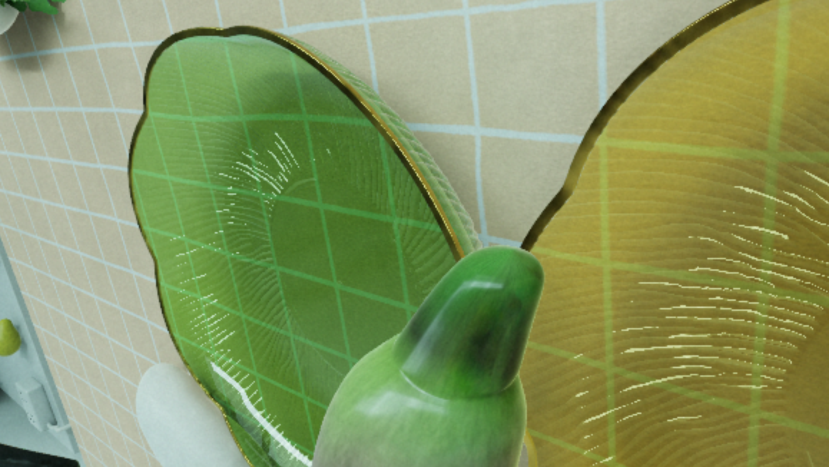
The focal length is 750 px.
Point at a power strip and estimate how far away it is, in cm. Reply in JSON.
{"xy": [42, 410], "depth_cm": 105.6}
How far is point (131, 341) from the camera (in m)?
0.61
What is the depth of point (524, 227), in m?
0.26
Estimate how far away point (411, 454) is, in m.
0.10
